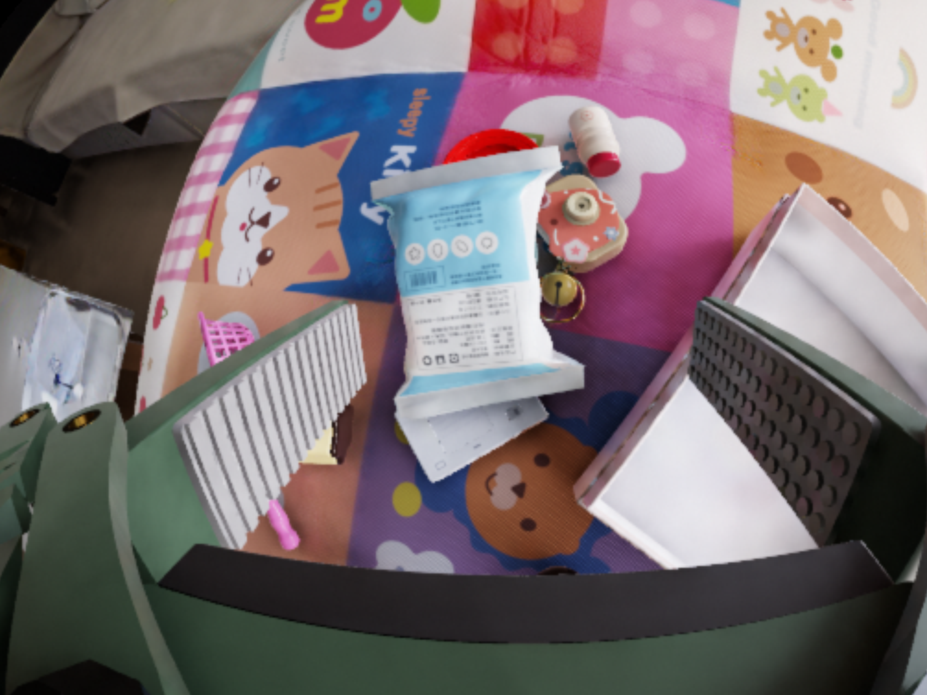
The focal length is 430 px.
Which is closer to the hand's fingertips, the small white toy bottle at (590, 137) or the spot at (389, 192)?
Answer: the spot at (389, 192)
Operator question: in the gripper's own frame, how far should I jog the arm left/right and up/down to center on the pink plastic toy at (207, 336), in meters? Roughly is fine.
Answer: 0.18 m to the left, 0.02 m down
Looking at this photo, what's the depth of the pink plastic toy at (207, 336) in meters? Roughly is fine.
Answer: about 0.20 m
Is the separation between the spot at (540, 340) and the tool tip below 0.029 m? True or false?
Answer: false
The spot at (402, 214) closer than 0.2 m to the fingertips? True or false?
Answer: true
